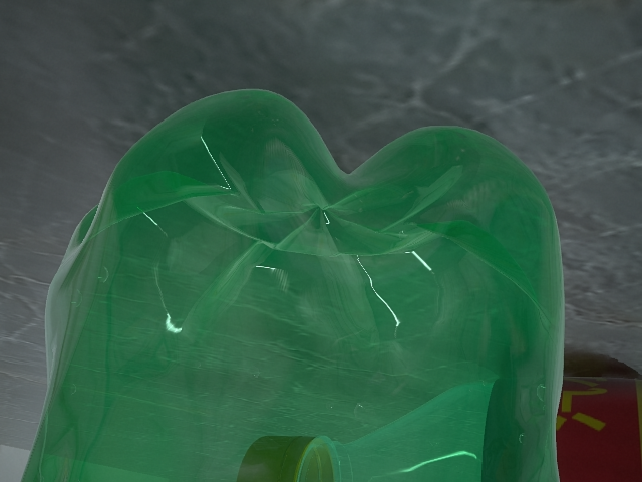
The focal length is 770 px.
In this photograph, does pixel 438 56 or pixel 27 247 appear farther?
pixel 27 247

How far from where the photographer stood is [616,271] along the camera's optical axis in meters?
0.122

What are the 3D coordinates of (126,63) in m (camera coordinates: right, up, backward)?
(-0.021, 0.019, -0.082)

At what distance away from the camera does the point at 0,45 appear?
0.081 metres

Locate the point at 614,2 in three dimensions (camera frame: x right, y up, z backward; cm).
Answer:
(2.6, 2.1, -6.8)

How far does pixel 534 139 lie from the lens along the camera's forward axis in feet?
0.291

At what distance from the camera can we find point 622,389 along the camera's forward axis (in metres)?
0.164

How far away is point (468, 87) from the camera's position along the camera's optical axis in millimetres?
81

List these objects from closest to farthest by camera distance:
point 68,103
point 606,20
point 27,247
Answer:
point 606,20, point 68,103, point 27,247

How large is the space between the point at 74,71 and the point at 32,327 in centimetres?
11.2

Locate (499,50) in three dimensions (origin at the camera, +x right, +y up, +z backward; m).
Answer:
(0.017, 0.019, -0.075)

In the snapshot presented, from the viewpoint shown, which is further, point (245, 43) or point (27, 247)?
point (27, 247)

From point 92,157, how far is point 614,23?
66 millimetres

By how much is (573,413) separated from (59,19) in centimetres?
12.6

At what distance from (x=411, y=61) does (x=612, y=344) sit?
101mm

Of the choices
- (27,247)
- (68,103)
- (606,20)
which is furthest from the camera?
(27,247)

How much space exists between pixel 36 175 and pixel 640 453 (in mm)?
120

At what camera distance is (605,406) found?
0.158m

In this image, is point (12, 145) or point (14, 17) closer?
point (14, 17)

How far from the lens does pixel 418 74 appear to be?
80 millimetres

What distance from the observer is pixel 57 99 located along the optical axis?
0.090 meters

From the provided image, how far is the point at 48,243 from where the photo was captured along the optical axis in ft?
0.430
